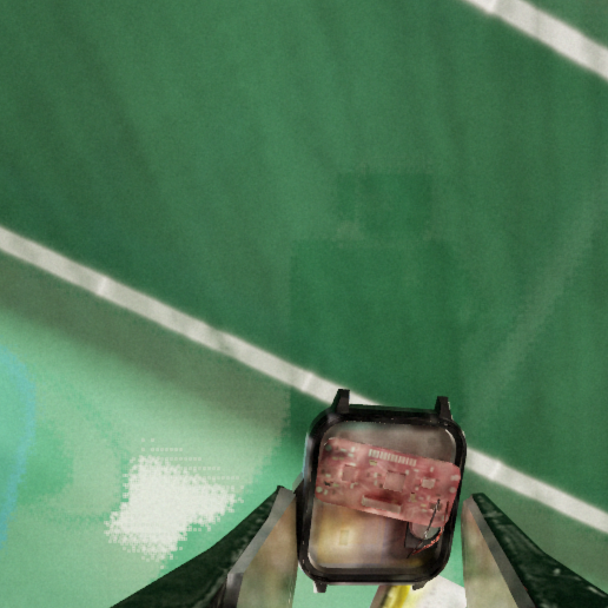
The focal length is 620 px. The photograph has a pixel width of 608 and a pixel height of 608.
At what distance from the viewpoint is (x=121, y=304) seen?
0.198 meters

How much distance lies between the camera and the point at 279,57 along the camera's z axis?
181 mm

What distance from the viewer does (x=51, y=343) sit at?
7.96 inches

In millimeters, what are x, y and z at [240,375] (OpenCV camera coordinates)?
(-19, 23, 197)

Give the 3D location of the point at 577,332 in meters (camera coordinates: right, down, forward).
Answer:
(0.084, 0.009, 0.182)

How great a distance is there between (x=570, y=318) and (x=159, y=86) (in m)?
0.136

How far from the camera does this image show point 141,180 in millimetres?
191

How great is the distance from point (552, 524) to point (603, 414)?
0.136 feet

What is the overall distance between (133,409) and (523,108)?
0.485ft

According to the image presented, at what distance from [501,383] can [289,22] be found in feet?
0.393

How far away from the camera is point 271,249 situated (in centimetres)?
18.9

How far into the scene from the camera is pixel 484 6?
172 mm

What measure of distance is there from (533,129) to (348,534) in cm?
12.2

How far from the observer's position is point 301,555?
5.35 inches

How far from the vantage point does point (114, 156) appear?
190 mm

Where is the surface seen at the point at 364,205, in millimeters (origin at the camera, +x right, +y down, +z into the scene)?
(19, -28, 184)

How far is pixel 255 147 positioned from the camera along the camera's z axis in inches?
7.29
